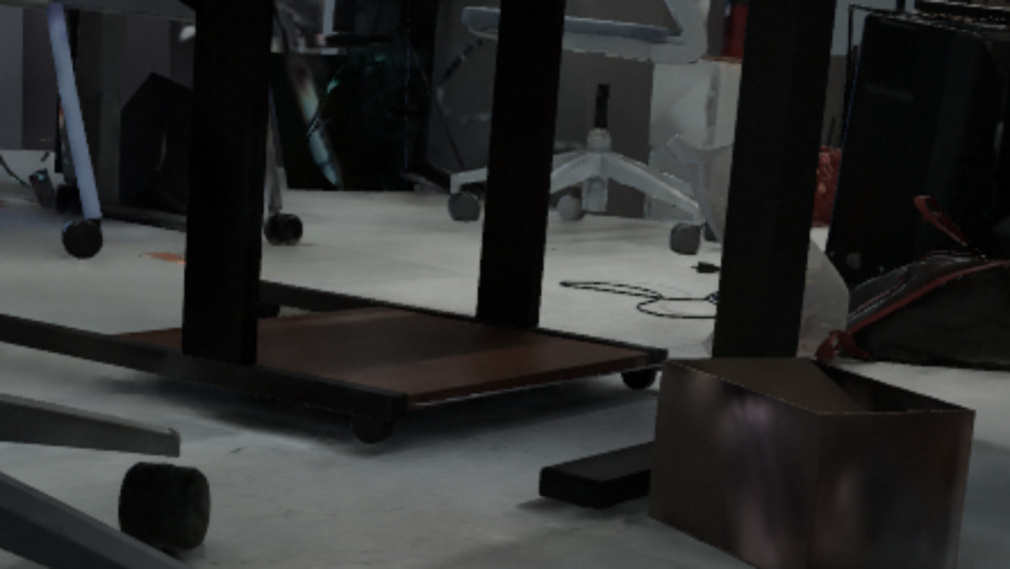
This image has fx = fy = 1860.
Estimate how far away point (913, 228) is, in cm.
304.7
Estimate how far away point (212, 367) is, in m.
1.869
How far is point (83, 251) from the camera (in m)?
2.890
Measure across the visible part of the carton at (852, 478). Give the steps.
Actual size ≈ 27.5 cm
Endpoints: (652, 454), (963, 492)
Apparent size = √((963 - 652)² + (492 - 454)²) = 313 px
